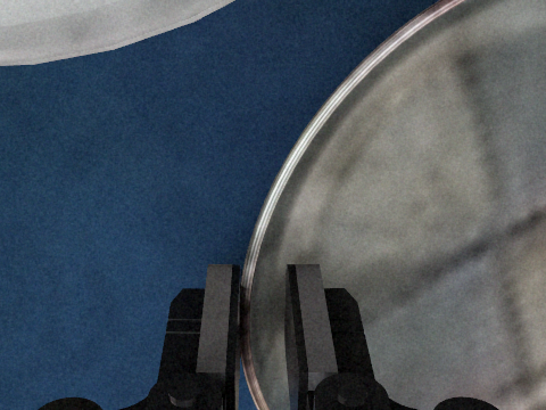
deeper of the surface at (87, 287) and the surface at (504, 276): surface at (87, 287)
closer to viewer the surface at (358, 278) vs the surface at (204, 251): surface at (358, 278)
depth difference (the surface at (211, 75) farther than the surface at (364, 131)) (inches): 1.5
Distance (the surface at (504, 276), the surface at (358, 278)) (inches): 1.6
the surface at (528, 317) observed depth (inches): 8.6
